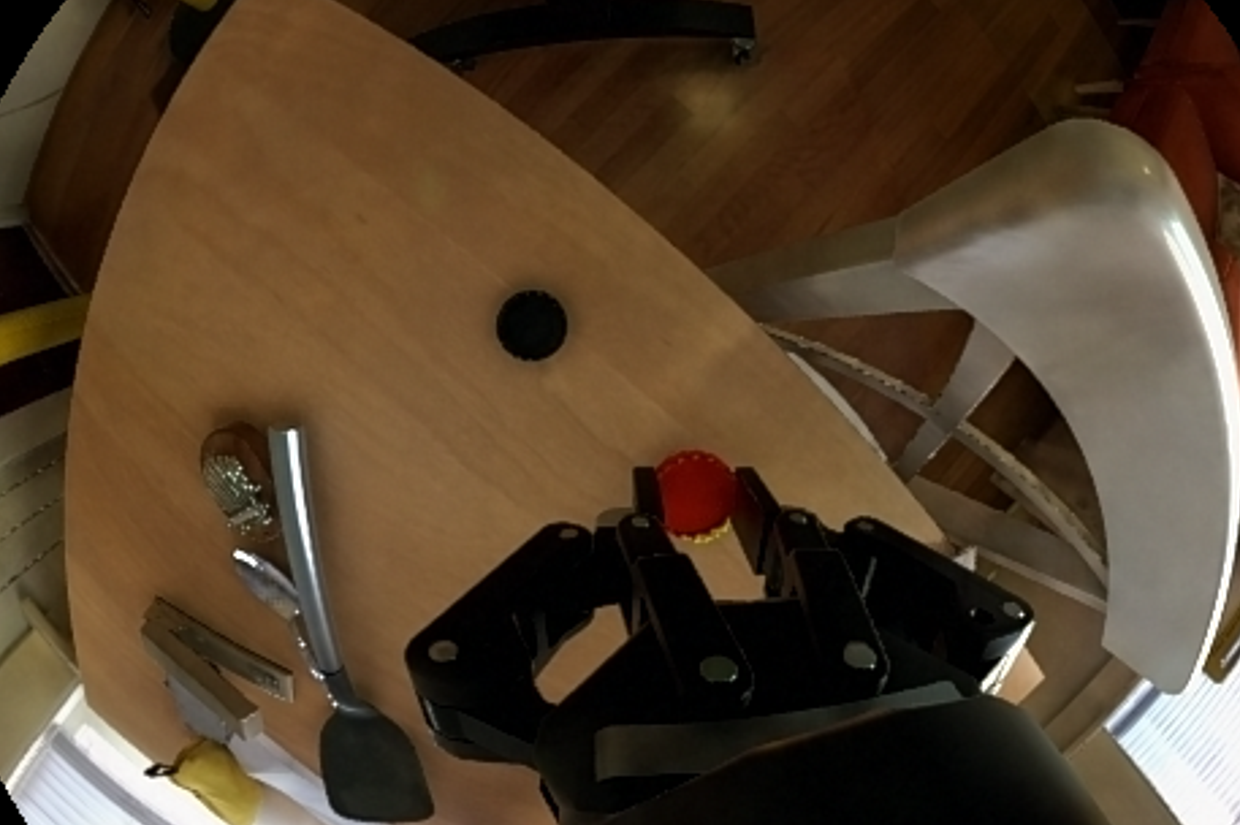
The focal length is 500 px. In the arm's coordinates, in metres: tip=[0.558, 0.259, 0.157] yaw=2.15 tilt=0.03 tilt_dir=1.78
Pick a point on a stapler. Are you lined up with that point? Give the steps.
Stapler: pixel (221, 698)
Where the gripper would land: (664, 426)
Offset right in the image ≈ -0.305 m
Offset up in the image ≈ -0.181 m
Image right, in the arm's axes = (cos(yaw), sin(yaw)) = (cos(2.15), sin(2.15)) = (-0.547, 0.837)
Image up, in the arm's axes = (-sin(yaw), cos(yaw)) = (-0.837, -0.547)
Move = offset right × image right + offset up × image up = -0.305 × (-0.547, 0.837) + (-0.181) × (-0.837, -0.547) = (0.318, -0.156) m
Target = tip + move = (0.558, 0.259) + (0.318, -0.156) = (0.876, 0.103) m
Length of the move = √(0.318² + (-0.156)²) = 0.354 m
Lined up (within 0.02 m)? 0.354 ≥ 0.02, so no
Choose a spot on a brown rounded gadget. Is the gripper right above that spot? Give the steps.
Brown rounded gadget: pixel (229, 473)
Where the gripper would land: (664, 426)
Offset right in the image ≈ -0.233 m
Offset up in the image ≈ -0.016 m
Image right, in the arm's axes = (cos(yaw), sin(yaw)) = (cos(2.15), sin(2.15)) = (-0.547, 0.837)
Image up, in the arm's axes = (-sin(yaw), cos(yaw)) = (-0.837, -0.547)
Move = offset right × image right + offset up × image up = -0.233 × (-0.547, 0.837) + (-0.016) × (-0.837, -0.547) = (0.141, -0.186) m
Target = tip + move = (0.558, 0.259) + (0.141, -0.186) = (0.699, 0.073) m
Length of the move = √(0.141² + (-0.186)²) = 0.233 m
Lined up (within 0.02 m)? 0.233 ≥ 0.02, so no
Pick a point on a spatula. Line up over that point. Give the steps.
Spatula: pixel (351, 761)
Where the gripper would land: (664, 426)
Offset right in the image ≈ -0.231 m
Offset up in the image ≈ -0.264 m
Image right, in the arm's axes = (cos(yaw), sin(yaw)) = (cos(2.15), sin(2.15)) = (-0.547, 0.837)
Image up, in the arm's axes = (-sin(yaw), cos(yaw)) = (-0.837, -0.547)
Move = offset right × image right + offset up × image up = -0.231 × (-0.547, 0.837) + (-0.264) × (-0.837, -0.547) = (0.347, -0.049) m
Target = tip + move = (0.558, 0.259) + (0.347, -0.049) = (0.905, 0.210) m
Length of the move = √(0.347² + (-0.049)²) = 0.350 m
Lined up before the move (within 0.02 m)? 0.350 ≥ 0.02, so no
